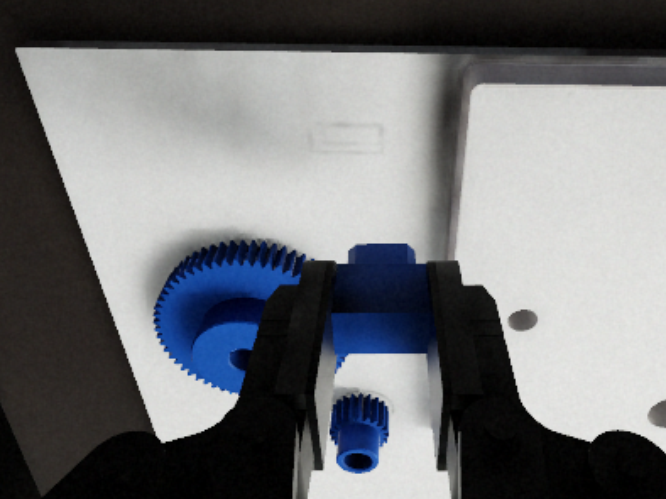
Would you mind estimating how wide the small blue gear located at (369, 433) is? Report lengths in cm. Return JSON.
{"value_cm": 2}

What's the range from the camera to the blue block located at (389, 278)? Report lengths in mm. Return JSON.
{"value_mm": 123}

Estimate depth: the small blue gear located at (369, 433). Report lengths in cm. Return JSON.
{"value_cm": 20}

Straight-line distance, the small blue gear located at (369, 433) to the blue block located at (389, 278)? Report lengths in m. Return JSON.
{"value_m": 0.10}

